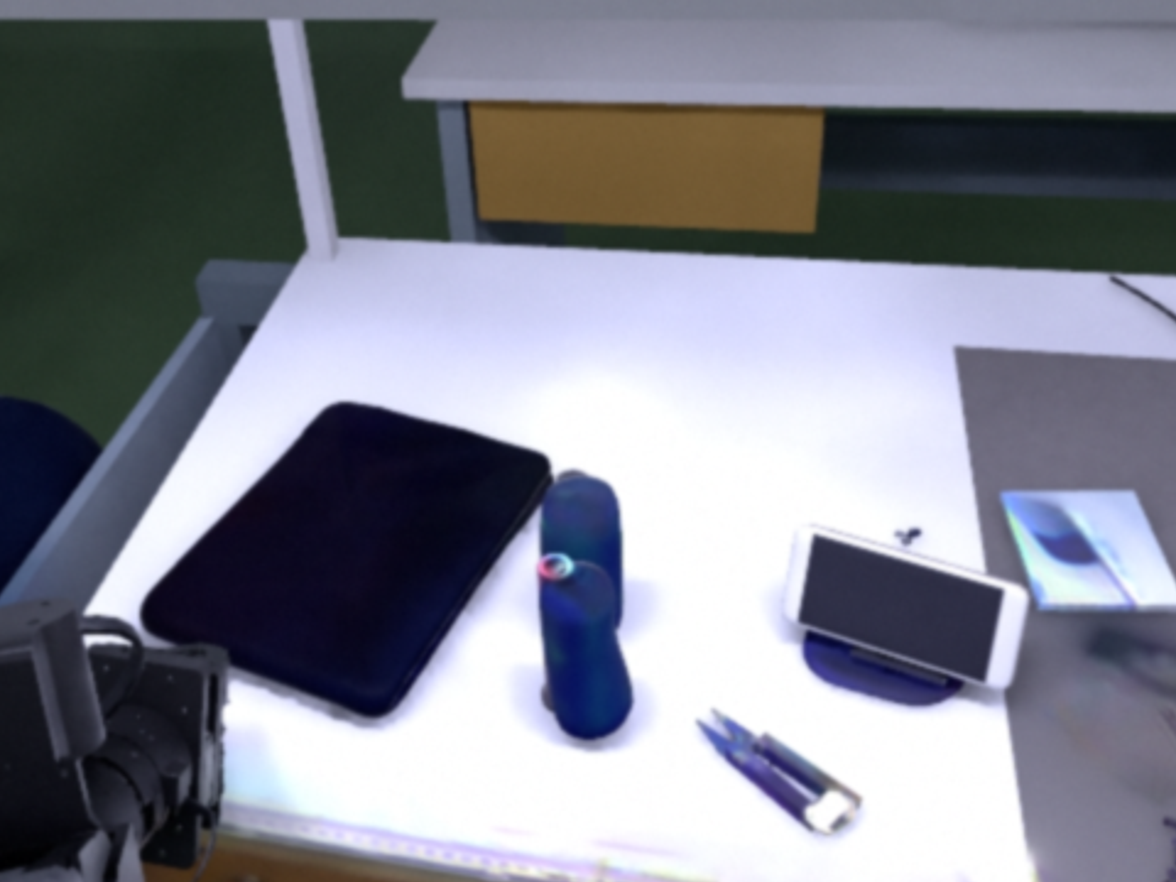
**At what distance from the camera does the white smartphone appear (centimetres)? Tell me briefly.**
Roughly 72.8 cm from the viewpoint.

**Teleop here, how wide is the white smartphone so I can set the jaws (centimetres)? Tell me briefly.**
5.9 cm or so.

**What's the real length of the white smartphone, longest dimension (centimetres)? Tell me briefly.**
Maybe 12.4 cm.

**What depth does the camera see the black rounded rectangular slab at x=341, y=603 at (centimetres)? Answer in a sentence.**
That's 81.7 cm.

